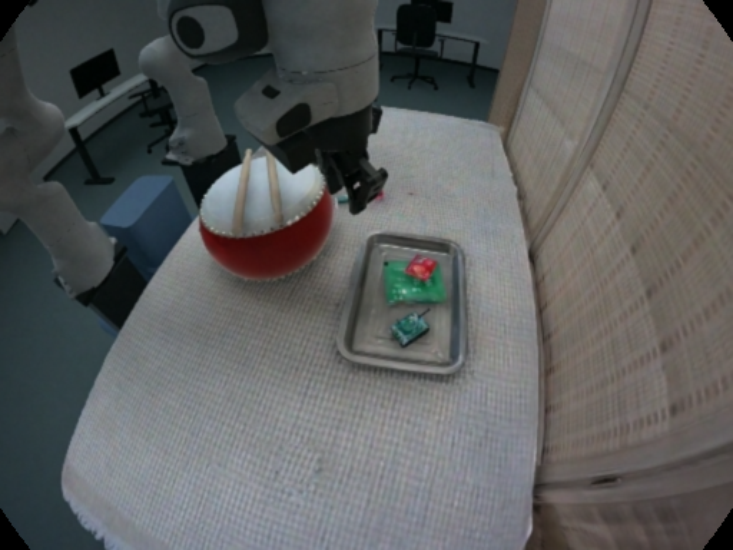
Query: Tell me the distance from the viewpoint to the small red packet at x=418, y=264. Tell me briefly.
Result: 49.7 cm.
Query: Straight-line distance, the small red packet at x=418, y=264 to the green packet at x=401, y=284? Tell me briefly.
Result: Close to 4.7 cm.
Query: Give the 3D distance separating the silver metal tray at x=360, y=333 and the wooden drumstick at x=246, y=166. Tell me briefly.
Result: I'd say 33.2 cm.
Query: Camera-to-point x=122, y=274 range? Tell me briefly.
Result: Maybe 52.8 cm.
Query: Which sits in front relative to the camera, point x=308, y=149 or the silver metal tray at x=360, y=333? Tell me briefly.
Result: Point x=308, y=149, it seems.
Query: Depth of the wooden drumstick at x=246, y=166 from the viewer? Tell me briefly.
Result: 45.7 cm or so.
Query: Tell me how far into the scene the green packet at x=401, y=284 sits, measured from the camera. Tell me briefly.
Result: Roughly 48.3 cm.
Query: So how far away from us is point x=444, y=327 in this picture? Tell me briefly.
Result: Looks like 44.4 cm.
